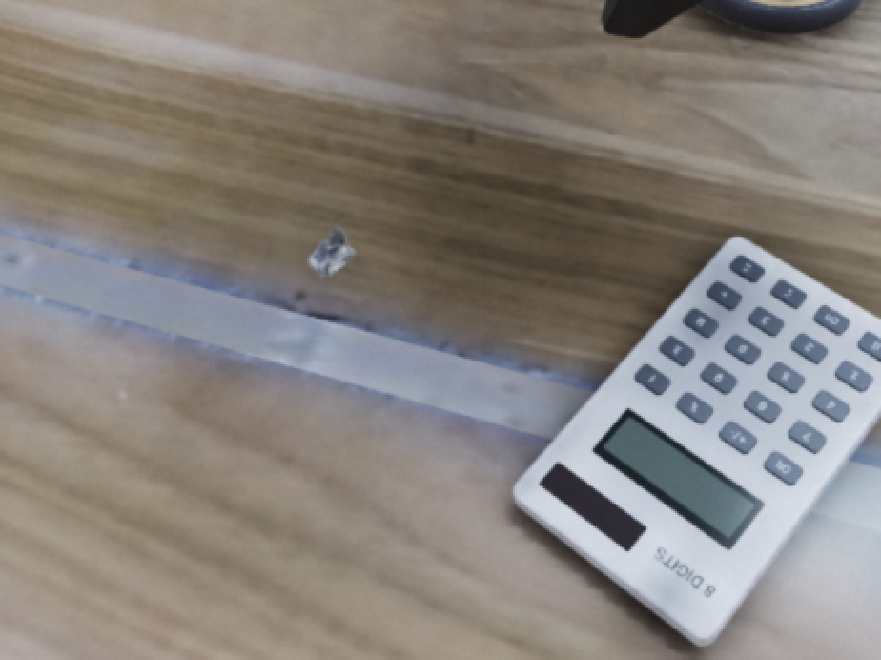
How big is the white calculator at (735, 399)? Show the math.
Real size ≈ 8.6 cm
Edges: (605, 573), (821, 285)
Size in pixels = √((821 - 605)² + (573 - 285)²) = 360 px
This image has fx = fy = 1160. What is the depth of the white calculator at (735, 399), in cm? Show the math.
Depth = focal length × real size / size in pixels = 1160 × 8.6 / 360 = 27.7 cm
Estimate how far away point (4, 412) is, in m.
0.290
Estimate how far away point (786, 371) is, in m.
0.267
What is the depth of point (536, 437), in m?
0.274
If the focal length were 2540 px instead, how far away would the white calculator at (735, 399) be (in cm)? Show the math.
Depth = focal length × real size / size in pixels = 2540 × 8.6 / 360 = 60.7 cm
